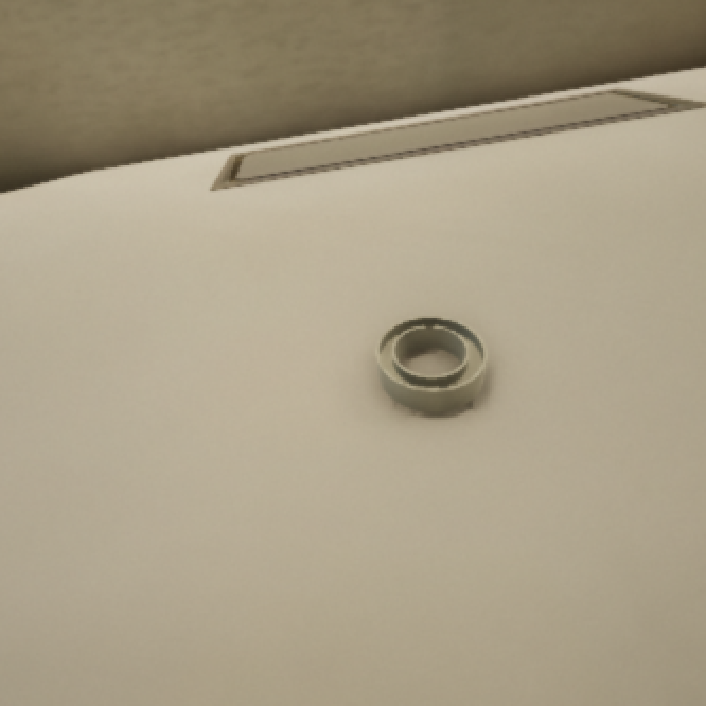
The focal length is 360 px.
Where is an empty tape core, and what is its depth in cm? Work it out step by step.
Location: (471, 353)
Edges: (377, 363), (484, 363)
Size in the image = 484 − 377 = 107 px
Actual size ≈ 3.8 cm
Depth = focal length × actual size ÷ size in the image = 360 × 3.8 ÷ 107 = 12.8 cm
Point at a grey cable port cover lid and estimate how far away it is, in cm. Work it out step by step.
Location: (344, 149)
Edges: (239, 168), (644, 99)
Size in the image = √((644 − 239)² + (168 − 99)²) = 411 px
Actual size ≈ 45.7 cm
Depth = focal length × actual size ÷ size in the image = 360 × 45.7 ÷ 411 = 40.0 cm
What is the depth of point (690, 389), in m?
0.12
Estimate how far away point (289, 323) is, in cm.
17.4
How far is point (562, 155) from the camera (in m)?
0.30
